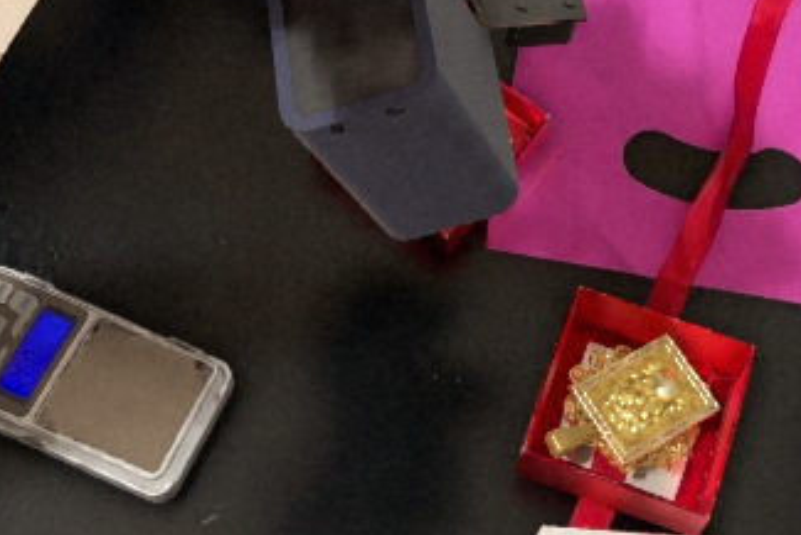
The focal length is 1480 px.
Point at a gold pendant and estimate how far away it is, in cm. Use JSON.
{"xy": [639, 400], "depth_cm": 60.1}
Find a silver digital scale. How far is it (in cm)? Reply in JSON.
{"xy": [94, 390], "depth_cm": 59.9}
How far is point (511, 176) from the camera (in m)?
0.463
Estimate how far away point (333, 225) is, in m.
0.661
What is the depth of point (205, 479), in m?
0.599
